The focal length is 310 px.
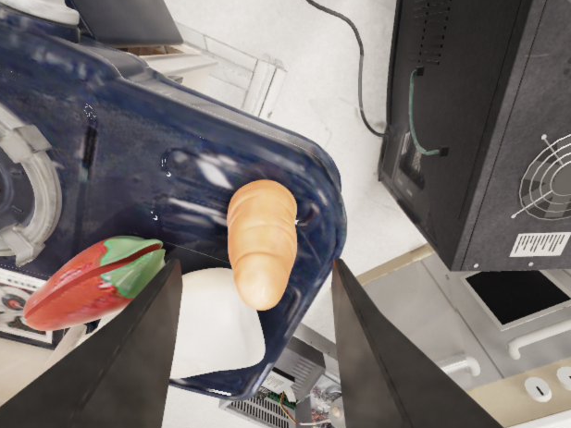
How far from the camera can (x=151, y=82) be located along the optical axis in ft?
0.452

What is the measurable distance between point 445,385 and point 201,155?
0.360ft

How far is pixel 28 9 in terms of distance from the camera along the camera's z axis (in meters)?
0.105

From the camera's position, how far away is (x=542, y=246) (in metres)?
0.385

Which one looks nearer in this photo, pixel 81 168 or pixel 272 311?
pixel 81 168

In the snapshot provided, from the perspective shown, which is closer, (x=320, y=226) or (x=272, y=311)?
(x=320, y=226)

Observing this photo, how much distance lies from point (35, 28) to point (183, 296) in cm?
11.7

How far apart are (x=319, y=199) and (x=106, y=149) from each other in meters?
0.092

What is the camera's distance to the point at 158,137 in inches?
4.81

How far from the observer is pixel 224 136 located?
0.406 ft

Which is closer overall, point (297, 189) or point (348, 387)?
point (348, 387)

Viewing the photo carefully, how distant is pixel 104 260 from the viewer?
0.120 m

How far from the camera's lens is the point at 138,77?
0.136 m

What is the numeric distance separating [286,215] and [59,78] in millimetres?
98

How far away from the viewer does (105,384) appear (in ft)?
0.202

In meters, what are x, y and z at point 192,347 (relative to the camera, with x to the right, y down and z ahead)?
(-0.042, 0.060, 0.136)

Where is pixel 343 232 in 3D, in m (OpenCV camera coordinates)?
(0.028, 0.009, 0.150)
